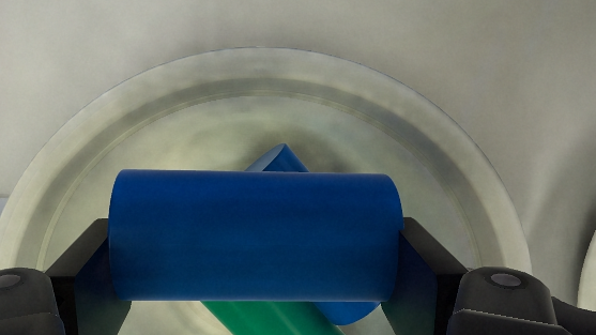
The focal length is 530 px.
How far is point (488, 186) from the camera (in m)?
0.14
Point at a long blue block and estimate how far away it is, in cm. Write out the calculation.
Pixel: (225, 222)
Edges: (107, 234), (399, 236)
Size in the image = sqrt((399 - 107)**2 + (236 - 234)**2) = 292 px
Real size ~ 5.9 cm
Distance = focal length * real size / size in the image = 530 * 5.9 / 292 = 10.7 cm
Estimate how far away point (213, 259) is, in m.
0.11
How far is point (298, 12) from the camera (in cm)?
18.6
